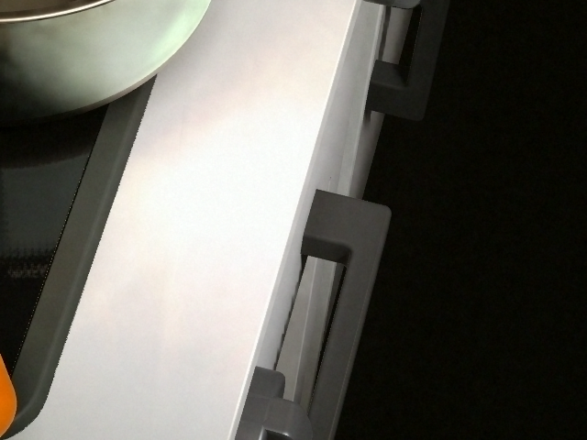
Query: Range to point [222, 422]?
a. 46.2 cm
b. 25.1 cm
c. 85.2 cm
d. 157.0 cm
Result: a
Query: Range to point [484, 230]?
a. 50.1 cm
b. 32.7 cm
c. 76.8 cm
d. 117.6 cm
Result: d
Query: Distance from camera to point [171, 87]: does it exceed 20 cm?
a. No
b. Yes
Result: b
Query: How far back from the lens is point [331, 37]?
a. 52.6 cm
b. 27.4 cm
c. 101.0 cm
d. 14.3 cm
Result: a
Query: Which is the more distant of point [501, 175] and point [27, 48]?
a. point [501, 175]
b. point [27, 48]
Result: a
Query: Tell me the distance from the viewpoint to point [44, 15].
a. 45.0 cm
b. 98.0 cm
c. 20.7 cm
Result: a
